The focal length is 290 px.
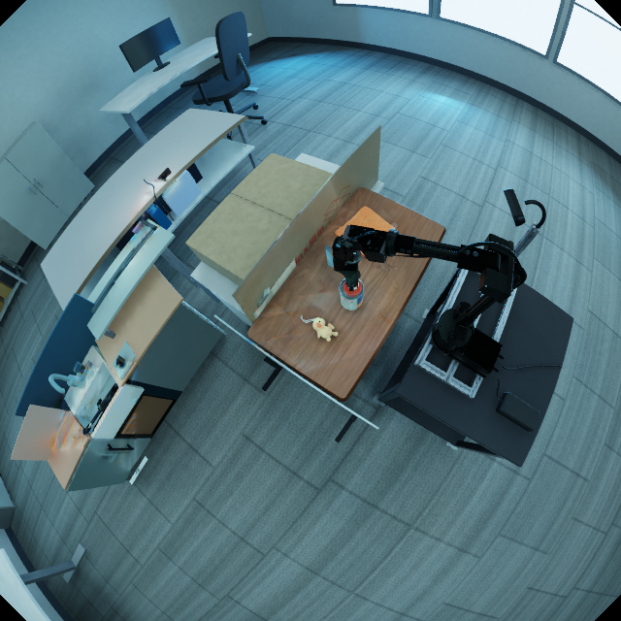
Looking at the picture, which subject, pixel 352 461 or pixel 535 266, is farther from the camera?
pixel 535 266

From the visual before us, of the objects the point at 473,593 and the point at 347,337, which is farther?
the point at 473,593

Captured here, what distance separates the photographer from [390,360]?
141.2cm

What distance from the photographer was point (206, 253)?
90.1cm

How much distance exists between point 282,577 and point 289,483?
58.3 cm

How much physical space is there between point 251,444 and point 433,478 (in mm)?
930

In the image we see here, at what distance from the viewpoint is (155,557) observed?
3.712 ft

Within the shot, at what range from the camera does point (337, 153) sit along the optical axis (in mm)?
1980

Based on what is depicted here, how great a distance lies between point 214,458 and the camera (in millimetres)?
1341

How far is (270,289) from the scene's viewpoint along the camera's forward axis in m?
0.807

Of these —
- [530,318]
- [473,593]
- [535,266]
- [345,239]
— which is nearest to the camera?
[345,239]

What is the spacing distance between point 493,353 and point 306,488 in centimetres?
108.6

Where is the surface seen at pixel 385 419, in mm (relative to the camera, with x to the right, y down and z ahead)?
(366, 532, 1313)

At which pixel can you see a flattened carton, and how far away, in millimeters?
[290,249], 787 millimeters

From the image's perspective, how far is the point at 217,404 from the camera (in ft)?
4.742

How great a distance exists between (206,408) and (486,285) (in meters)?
1.467

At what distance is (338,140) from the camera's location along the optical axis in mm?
2042

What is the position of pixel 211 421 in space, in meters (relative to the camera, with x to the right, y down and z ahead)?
(-0.534, 0.596, 1.415)
